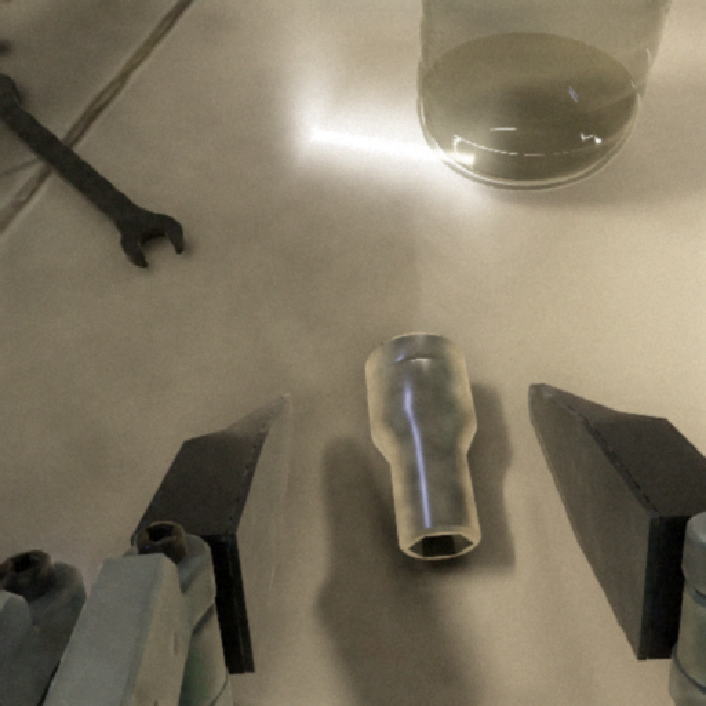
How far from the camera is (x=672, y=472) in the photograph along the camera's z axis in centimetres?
8.7

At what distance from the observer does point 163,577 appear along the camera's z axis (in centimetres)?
6.0

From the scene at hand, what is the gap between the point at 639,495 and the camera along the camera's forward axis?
0.272 ft

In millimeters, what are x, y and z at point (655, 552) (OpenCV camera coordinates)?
(35, 23, 80)

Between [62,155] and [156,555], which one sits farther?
[62,155]

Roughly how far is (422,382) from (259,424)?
35mm

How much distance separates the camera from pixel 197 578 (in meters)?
0.072

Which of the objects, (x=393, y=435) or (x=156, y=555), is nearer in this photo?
(x=156, y=555)

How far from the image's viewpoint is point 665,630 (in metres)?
0.083

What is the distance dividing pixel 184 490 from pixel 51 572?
2.2 centimetres

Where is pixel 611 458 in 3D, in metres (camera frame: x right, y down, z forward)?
(0.035, 0.014, 0.092)

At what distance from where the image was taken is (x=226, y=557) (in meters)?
0.081

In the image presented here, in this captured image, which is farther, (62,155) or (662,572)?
(62,155)

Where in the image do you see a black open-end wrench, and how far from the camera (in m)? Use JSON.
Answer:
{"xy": [142, 221], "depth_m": 0.189}

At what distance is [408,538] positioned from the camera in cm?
12.0

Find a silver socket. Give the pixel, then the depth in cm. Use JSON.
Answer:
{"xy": [401, 417], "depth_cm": 12.9}

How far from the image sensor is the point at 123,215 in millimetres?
191

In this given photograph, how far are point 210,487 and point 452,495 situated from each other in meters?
0.048

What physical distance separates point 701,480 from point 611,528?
0.044ft
